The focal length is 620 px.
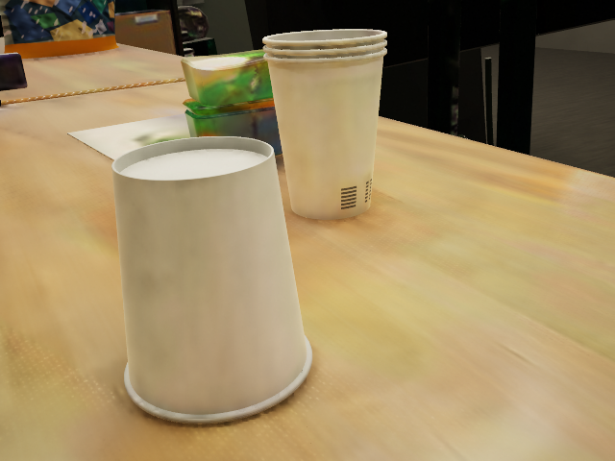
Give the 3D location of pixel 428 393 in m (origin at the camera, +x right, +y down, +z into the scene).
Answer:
(0.045, 0.061, 0.232)

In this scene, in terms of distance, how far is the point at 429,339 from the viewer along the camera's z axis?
0.266 m

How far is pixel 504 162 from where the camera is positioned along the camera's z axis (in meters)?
0.500

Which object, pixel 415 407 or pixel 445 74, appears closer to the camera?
pixel 415 407

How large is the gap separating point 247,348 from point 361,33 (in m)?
0.261

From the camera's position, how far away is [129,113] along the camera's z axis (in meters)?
0.778

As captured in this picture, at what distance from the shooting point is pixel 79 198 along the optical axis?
47.2 cm

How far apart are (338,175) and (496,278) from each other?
0.394 ft

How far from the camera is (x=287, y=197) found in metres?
0.449

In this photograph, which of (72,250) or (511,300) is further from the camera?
(72,250)

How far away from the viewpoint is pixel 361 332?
10.78 inches

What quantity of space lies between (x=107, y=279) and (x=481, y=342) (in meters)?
0.200

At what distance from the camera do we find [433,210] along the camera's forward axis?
1.340ft

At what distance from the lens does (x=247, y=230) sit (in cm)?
20.8

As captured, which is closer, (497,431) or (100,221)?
(497,431)

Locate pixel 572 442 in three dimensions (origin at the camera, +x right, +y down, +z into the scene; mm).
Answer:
(88, 70, 204)
